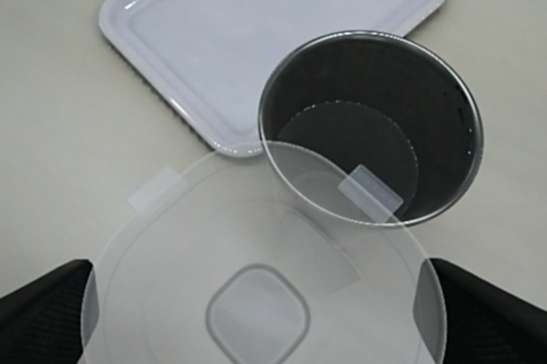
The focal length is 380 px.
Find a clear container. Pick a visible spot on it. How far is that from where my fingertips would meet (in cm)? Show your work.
Where the fingertips would meet: at (255, 285), depth ≈ 11.9 cm
Clear container: at (216, 338), depth ≈ 23.4 cm
Ahead = object depth − fingertip depth = 23.4 − 11.9 = 11.5 cm
Right of the fingertips ≈ -2.4 cm
Down from the fingertips ≈ 6.5 cm
Straight-line distance = √(ahead² + right² + down²) = √(11.5² + (-2.4)² + 6.5²) = 13.4 cm
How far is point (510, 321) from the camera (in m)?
0.079
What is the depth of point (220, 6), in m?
0.328
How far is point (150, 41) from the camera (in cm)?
31.5
